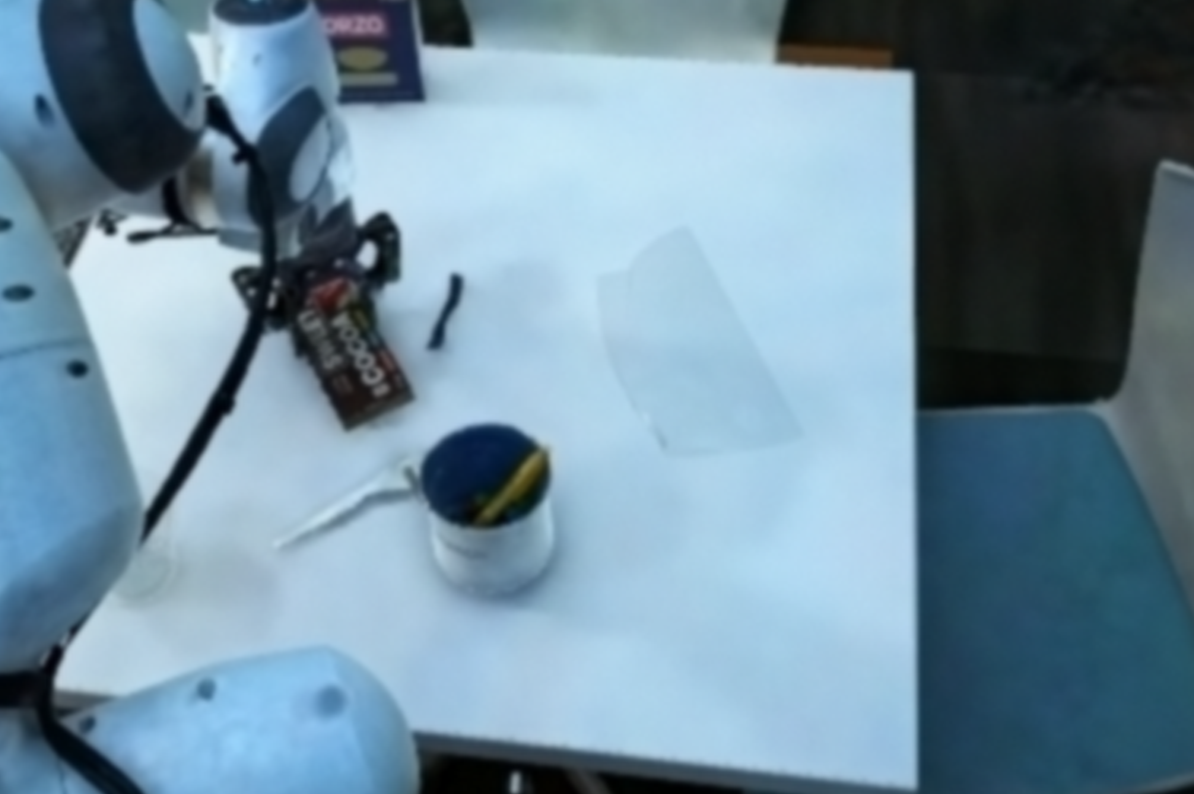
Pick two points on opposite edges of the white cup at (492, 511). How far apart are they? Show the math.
Real span ≈ 12.4 cm
Edge pixels: (459, 429), (522, 583)
Span in the image = √((522 − 459)² + (583 − 429)²) = 166 px
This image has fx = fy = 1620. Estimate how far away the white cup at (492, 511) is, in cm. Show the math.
Depth = focal length × real span ÷ span in the image = 1620 × 12.4 ÷ 166 = 121.0 cm
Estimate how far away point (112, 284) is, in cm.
146.6
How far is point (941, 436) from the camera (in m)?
1.62
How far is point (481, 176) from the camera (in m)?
1.54
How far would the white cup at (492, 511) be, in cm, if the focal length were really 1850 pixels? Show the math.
Depth = focal length × real span ÷ span in the image = 1850 × 12.4 ÷ 166 = 138.2 cm
